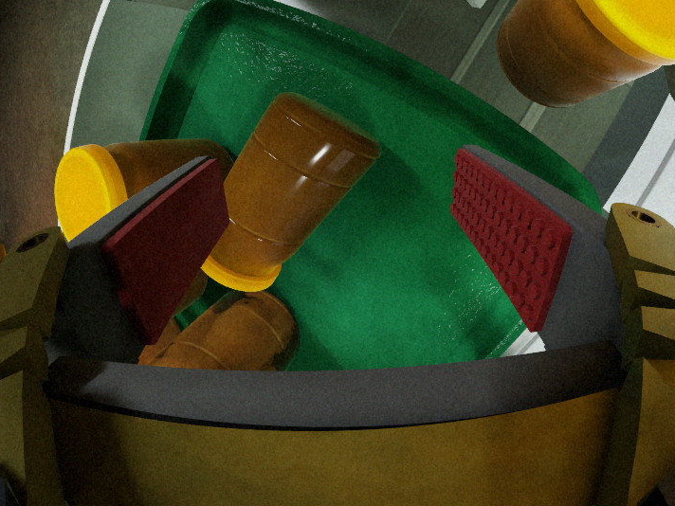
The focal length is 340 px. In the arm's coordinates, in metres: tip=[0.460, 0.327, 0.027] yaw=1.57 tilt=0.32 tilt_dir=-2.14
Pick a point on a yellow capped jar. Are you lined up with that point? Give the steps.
Yellow capped jar: pixel (299, 176)
Where the gripper would land: (387, 157)
Offset right in the picture ~ -0.033 m
Offset up in the picture ~ -0.005 m
Picture right, in the arm's axes = (cos(yaw), sin(yaw)) = (cos(1.57), sin(1.57)) = (0.001, 1.000)
Picture up, in the arm's axes = (-sin(yaw), cos(yaw)) = (-1.000, 0.001)
Move = offset right * picture right + offset up * picture up = -0.033 * (0.001, 1.000) + (-0.005) * (-1.000, 0.001) = (0.005, -0.033) m
Target = tip + move = (0.460, 0.327) + (0.005, -0.033) = (0.465, 0.294) m
Distance to move = sqrt(0.005**2 + (-0.033)**2) = 0.033 m
Lined up (within 0.02 m)? 0.033 >= 0.02, so no
